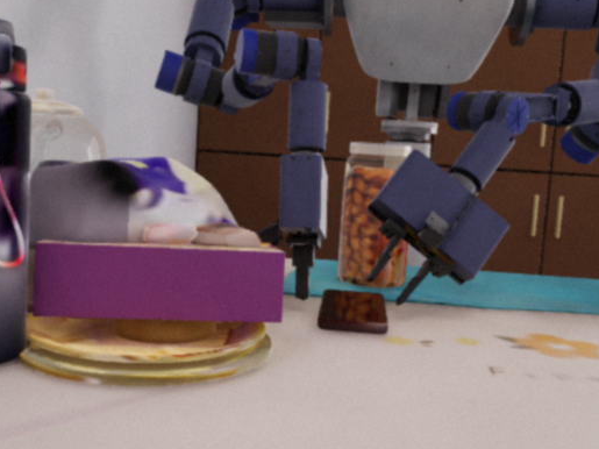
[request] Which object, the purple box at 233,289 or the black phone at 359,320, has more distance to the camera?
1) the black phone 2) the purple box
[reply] 1
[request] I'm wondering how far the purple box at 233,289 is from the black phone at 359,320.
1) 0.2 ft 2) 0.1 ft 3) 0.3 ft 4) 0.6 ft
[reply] 4
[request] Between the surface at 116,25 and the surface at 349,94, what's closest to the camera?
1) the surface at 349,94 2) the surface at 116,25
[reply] 2
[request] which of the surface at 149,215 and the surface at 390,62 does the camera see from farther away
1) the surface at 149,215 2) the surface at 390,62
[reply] 2
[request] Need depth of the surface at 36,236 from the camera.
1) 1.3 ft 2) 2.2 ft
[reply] 2
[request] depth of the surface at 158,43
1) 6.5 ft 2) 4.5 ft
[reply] 1
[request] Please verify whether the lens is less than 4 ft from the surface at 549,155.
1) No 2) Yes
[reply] 1
